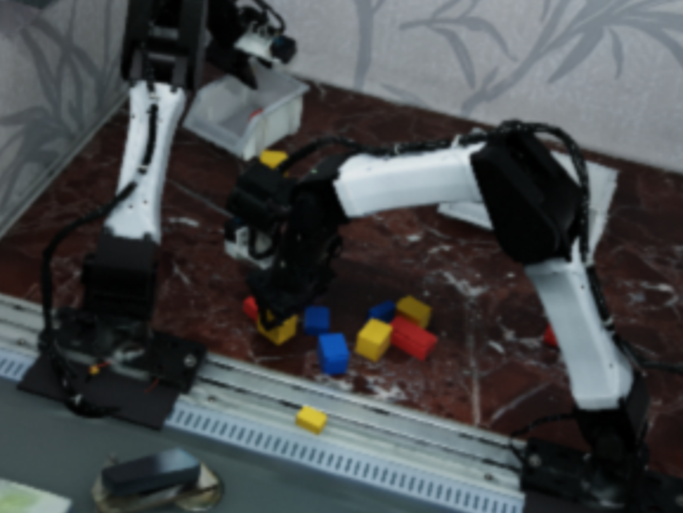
The direct distance between the surface at x=263, y=93 and the surface at x=658, y=351 works out to 78 cm.
The surface at x=658, y=351 is at a depth of 141 cm.
Of the surface at x=263, y=93 and the surface at x=485, y=424, the one nearer the lens is the surface at x=485, y=424.
